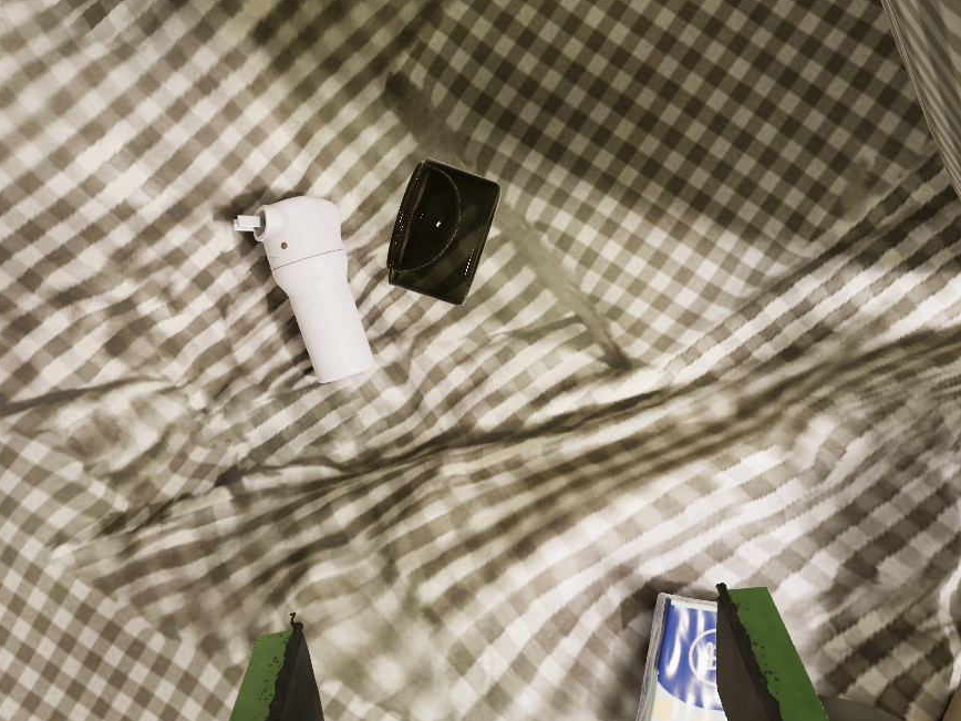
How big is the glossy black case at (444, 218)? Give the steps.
Real span: about 7.4 cm
Edges: (419, 294), (461, 169)
Apparent span = sqrt((461 - 419)^2 + (294 - 169)^2) = 132 px
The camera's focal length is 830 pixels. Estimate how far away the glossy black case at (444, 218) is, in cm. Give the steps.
Depth = focal length * real span / apparent span = 830 * 7.4 / 132 = 46.5 cm
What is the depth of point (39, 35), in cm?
43.4
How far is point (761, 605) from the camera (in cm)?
14.1
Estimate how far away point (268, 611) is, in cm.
42.7
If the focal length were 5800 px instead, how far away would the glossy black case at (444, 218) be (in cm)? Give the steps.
Depth = focal length * real span / apparent span = 5800 * 7.4 / 132 = 325.2 cm
